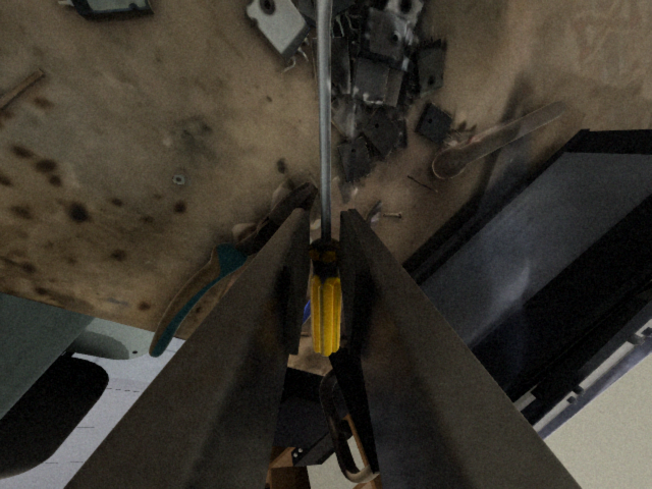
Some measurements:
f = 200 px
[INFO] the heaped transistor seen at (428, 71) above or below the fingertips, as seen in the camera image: above
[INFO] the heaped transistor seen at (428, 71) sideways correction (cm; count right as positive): 6.9
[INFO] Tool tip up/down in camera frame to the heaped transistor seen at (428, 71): up
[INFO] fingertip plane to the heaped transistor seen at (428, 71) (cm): 7.9
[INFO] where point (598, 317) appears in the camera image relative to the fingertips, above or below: below
